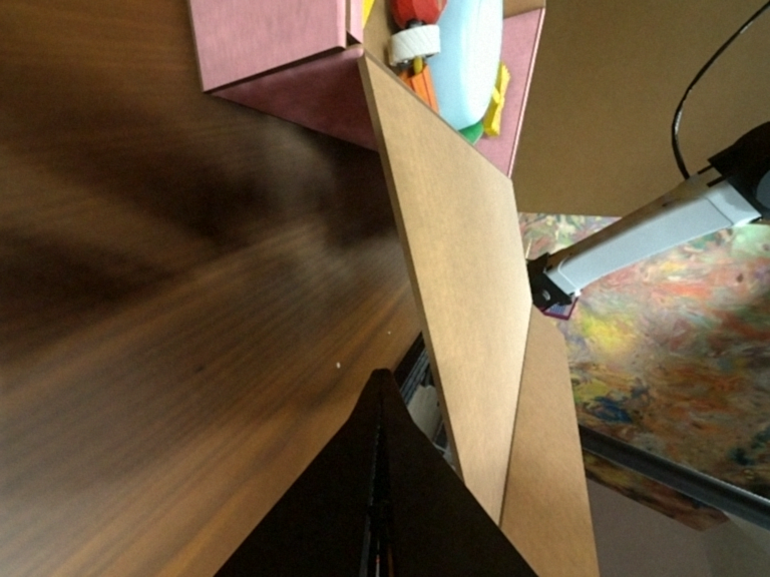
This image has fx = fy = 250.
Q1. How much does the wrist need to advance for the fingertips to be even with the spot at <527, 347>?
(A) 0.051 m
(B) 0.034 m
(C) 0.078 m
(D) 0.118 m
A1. (D)

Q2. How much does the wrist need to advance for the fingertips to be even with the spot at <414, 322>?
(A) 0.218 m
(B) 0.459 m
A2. (A)

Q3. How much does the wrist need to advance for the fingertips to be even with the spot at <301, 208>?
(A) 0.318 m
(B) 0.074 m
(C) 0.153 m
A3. (B)

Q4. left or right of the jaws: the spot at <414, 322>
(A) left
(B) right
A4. (B)

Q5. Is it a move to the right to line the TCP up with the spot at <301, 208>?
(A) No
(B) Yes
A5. (A)

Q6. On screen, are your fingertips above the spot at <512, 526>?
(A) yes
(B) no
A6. (A)

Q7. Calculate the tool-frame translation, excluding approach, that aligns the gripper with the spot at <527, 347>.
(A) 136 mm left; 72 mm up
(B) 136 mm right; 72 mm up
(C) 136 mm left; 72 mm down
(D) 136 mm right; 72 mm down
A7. (D)

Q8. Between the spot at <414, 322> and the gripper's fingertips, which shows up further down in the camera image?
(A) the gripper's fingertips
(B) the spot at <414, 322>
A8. (A)

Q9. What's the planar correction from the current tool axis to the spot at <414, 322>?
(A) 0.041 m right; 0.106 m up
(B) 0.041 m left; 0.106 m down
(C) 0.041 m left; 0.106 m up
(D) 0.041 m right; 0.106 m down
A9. (D)

